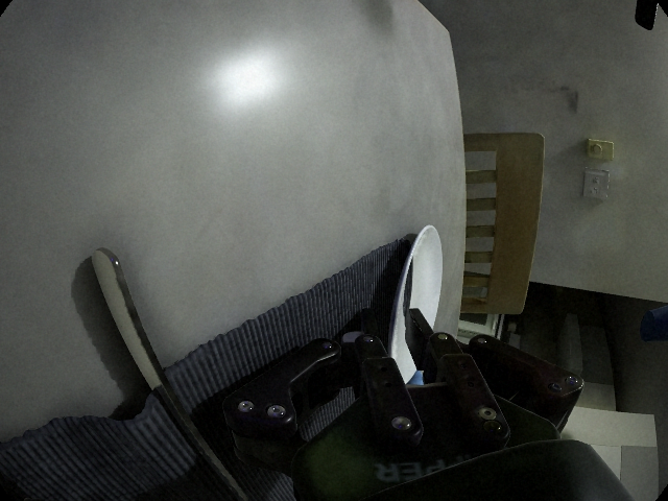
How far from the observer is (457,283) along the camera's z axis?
442mm

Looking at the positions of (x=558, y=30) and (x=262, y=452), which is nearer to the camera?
(x=262, y=452)

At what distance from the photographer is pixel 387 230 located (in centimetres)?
18.6

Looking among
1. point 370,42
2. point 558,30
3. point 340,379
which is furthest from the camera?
point 558,30

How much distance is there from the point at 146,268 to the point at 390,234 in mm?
156

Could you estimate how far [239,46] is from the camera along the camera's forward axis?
7.7 cm

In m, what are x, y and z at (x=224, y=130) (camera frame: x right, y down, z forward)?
(-0.036, -0.039, 0.081)

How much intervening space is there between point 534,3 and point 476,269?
1.293 metres

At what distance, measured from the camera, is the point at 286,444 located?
69mm

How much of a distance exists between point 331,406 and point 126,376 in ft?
0.405

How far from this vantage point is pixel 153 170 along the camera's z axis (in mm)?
65

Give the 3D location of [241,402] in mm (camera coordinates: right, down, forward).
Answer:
(-28, 46, 74)

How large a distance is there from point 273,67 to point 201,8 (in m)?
0.037

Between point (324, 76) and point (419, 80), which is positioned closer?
point (324, 76)

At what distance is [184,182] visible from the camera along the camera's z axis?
73 millimetres

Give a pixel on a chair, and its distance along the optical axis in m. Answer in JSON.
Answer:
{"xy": [521, 181], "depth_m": 0.438}

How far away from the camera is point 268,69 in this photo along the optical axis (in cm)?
9.0

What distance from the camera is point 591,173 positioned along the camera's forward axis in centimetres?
77.8
